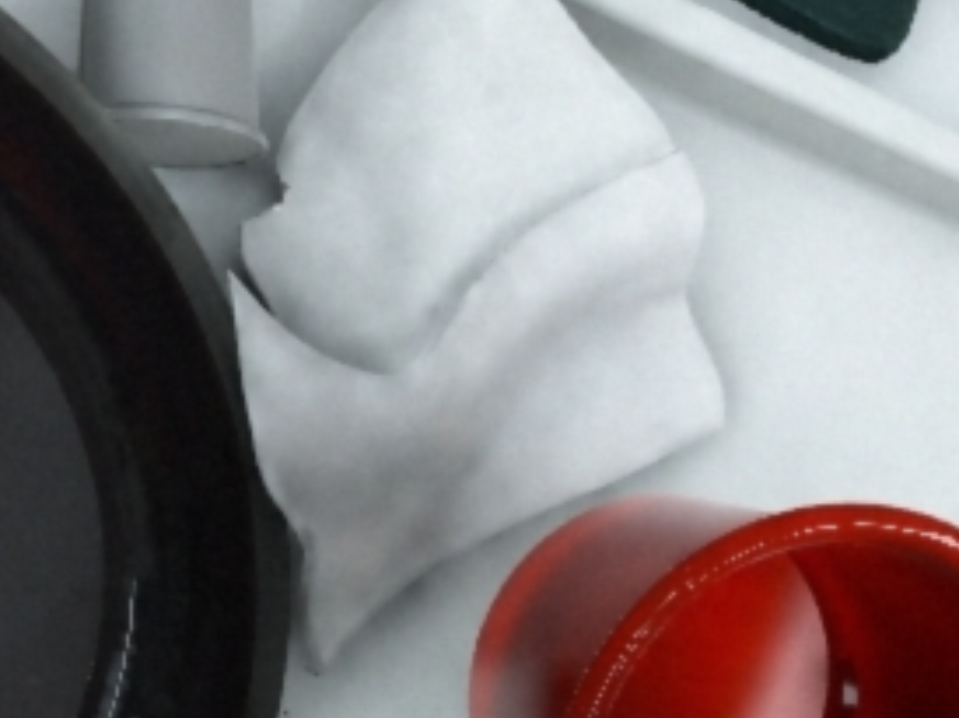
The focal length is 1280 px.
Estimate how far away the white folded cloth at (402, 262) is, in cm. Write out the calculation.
Physical span ≈ 12.5 cm
Edge pixels: (303, 102), (555, 507)
Span in pixels = √((555 - 303)² + (507 - 102)²) = 477 px
Distance from the camera = focal length · physical span / span in pixels = 1280 · 12.5 / 477 = 33.5 cm
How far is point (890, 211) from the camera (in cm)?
38.5
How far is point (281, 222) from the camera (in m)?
0.31
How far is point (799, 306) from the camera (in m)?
0.38
